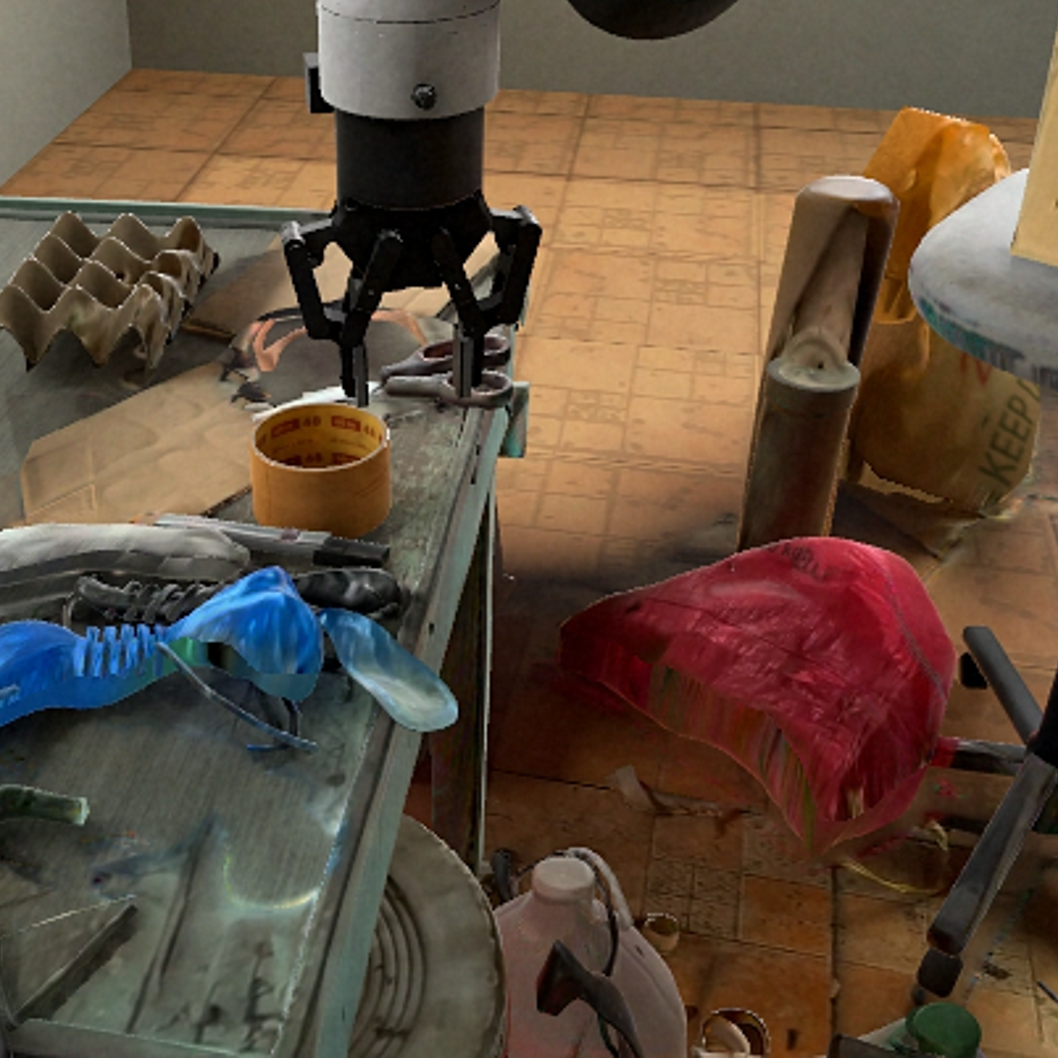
**width of the red woven sack seen at column 832, row 719? [mm] Answer in a sentence.**
The red woven sack seen at column 832, row 719 measures 322 mm across.

**Estimate depth: the crumpled blue plastic bag. [mm] Answer in a sentence.**
The crumpled blue plastic bag appears at a camera distance of 734 mm.

